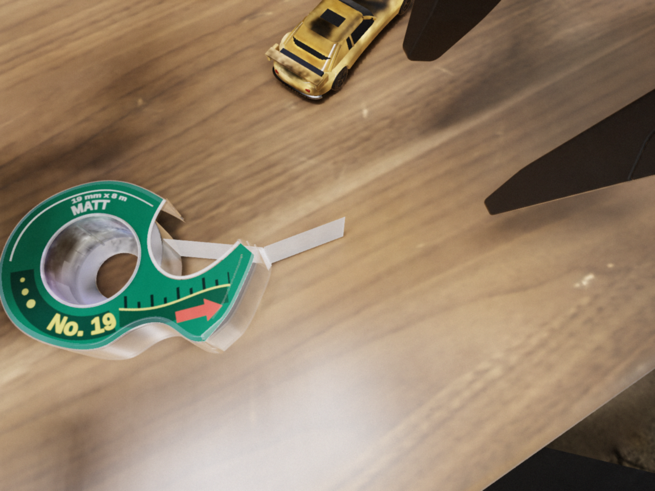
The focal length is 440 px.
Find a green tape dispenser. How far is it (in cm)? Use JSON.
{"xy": [50, 286], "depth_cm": 13.9}
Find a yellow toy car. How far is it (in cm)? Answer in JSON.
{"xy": [343, 35], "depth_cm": 17.3}
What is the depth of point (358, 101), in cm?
18.4
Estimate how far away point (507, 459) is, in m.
0.14
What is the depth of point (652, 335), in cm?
15.4
